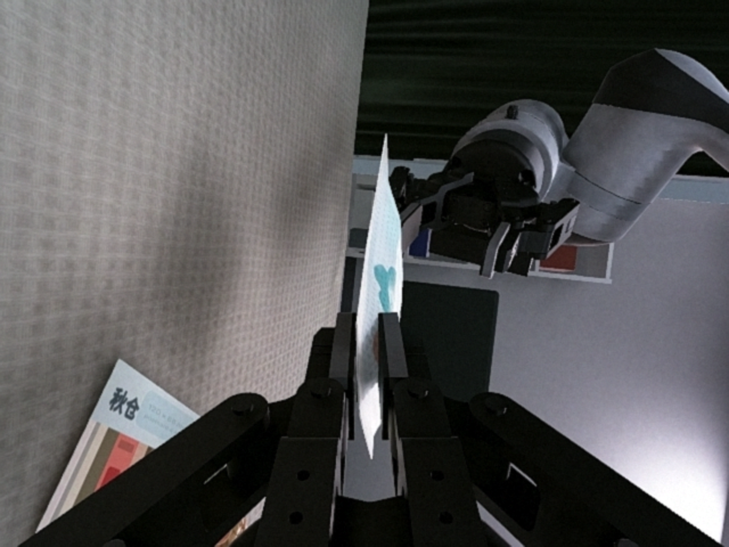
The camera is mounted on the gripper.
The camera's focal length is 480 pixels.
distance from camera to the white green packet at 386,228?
Around 7.0 in.

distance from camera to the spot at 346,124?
Around 22.2 in.

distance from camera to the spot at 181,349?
Around 10.5 in.

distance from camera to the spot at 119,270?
Around 8.3 in.

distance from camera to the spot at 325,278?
Around 21.4 in.

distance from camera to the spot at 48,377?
Around 7.1 in.

